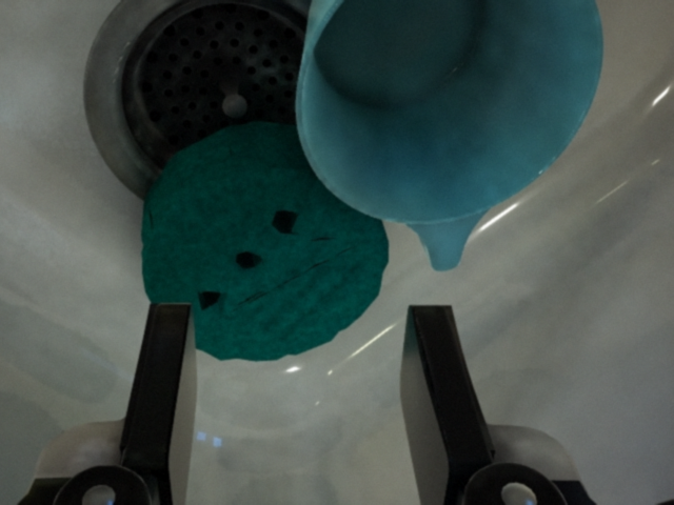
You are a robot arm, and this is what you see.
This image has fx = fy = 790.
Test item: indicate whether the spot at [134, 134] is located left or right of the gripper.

left

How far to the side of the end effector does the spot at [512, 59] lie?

right: 81 mm

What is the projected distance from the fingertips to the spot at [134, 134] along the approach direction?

175 mm

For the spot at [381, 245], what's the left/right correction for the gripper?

right: 39 mm

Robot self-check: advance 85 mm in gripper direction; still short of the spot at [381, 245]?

yes

